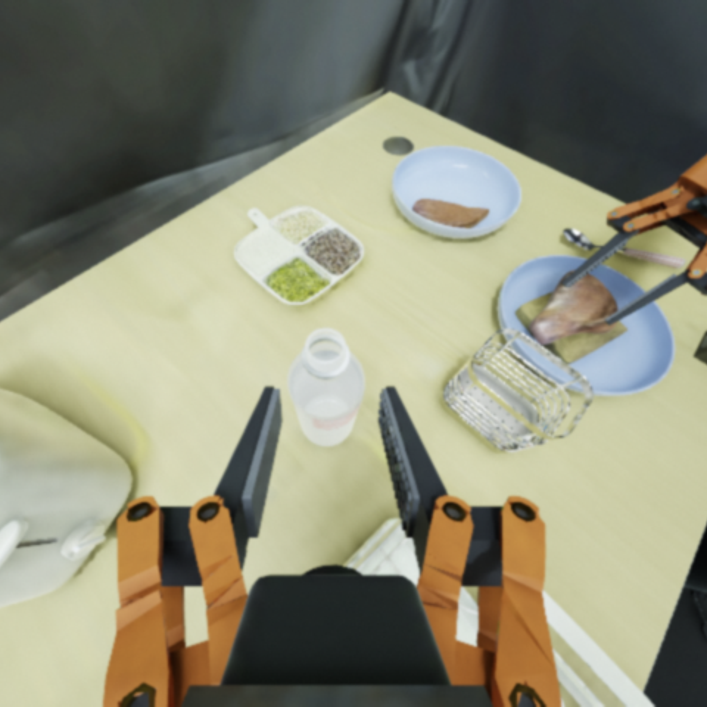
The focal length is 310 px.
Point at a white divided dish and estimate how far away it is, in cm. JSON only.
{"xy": [333, 279], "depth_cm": 44.4}
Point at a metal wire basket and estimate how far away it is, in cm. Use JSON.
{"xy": [485, 401], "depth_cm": 37.0}
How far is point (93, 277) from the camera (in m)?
0.469
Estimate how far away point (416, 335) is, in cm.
42.6
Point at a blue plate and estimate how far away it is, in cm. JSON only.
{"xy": [436, 173], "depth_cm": 57.3}
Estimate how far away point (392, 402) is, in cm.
13.9
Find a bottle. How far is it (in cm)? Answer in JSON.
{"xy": [332, 371], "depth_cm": 20.1}
